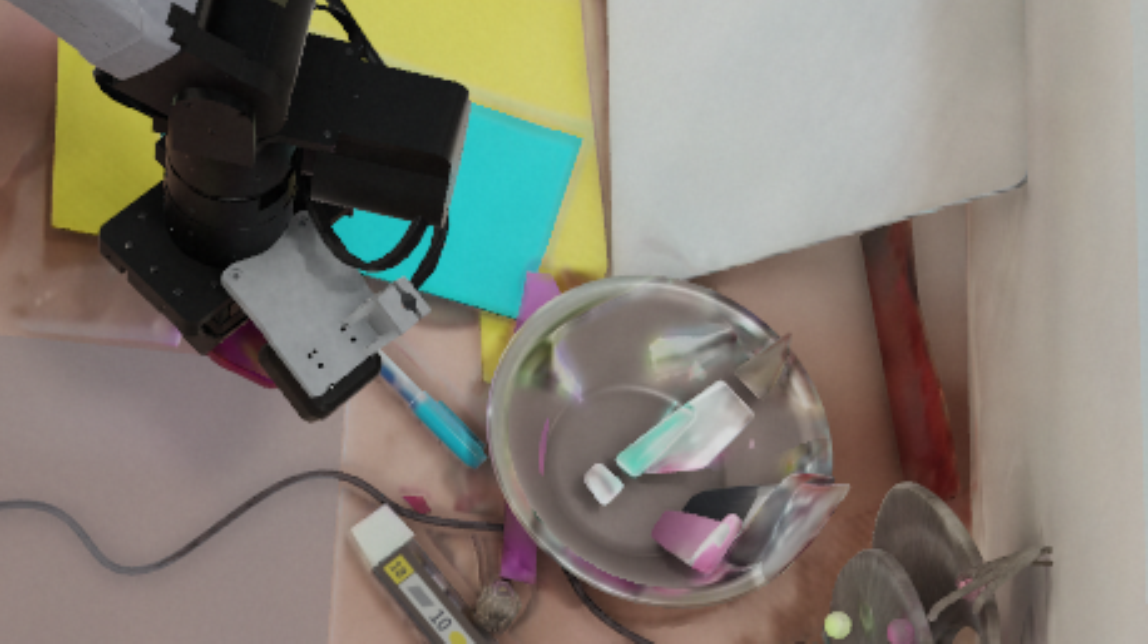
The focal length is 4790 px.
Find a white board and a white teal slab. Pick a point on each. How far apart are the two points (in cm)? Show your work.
White board: at (788, 121), depth ≈ 231.0 cm
White teal slab: at (685, 427), depth ≈ 230.1 cm
Difference in the image plane ≈ 15.5 cm
Depth difference = 231.0 - 230.1 = 0.9 cm
Total distance = √(difference in the image plane² + depth difference²) = √(15.5² + 0.9²) = 15.5 cm
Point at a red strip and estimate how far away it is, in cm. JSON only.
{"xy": [901, 337], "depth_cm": 237.8}
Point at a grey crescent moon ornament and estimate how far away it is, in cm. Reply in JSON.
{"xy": [923, 540], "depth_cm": 214.0}
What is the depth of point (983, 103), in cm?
222.6
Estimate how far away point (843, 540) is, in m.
2.348
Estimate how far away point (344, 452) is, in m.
2.302
